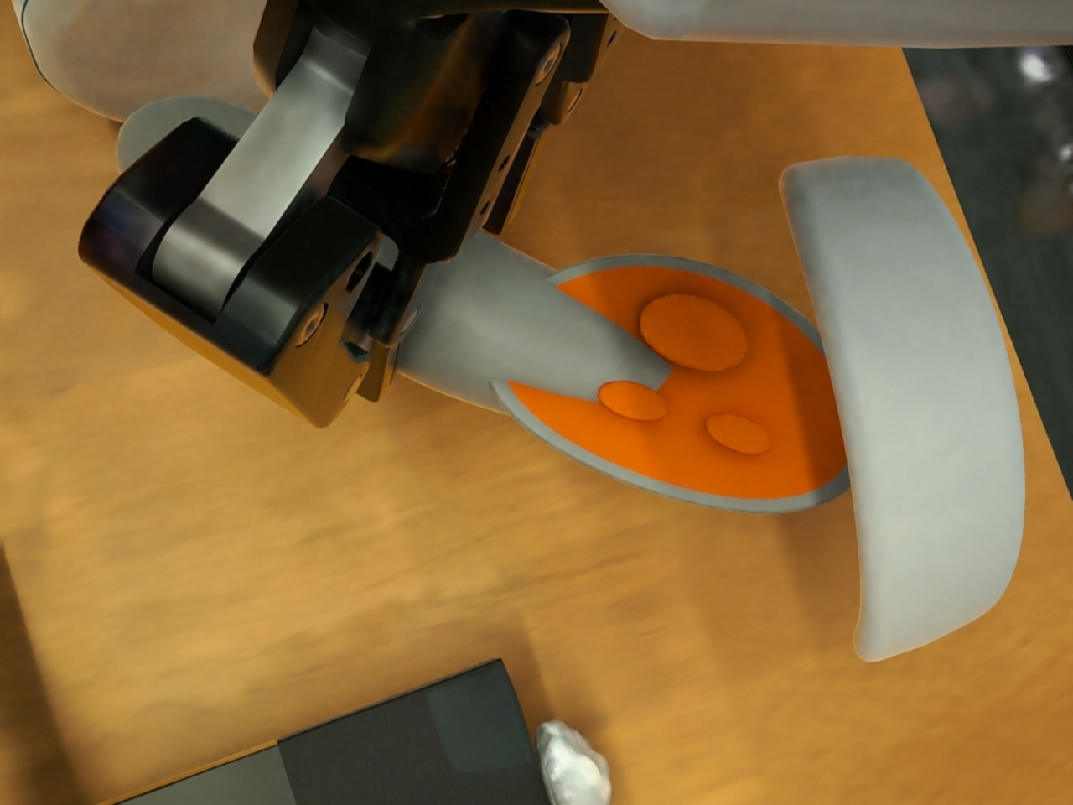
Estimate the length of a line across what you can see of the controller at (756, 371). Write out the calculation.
Physical size ≈ 7.6 cm
Edge pixels: (677, 500), (889, 157)
Apparent size = √((889 - 677)² + (500 - 157)²) = 403 px
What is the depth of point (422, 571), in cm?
30.2
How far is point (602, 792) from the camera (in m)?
0.242
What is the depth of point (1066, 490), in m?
0.330
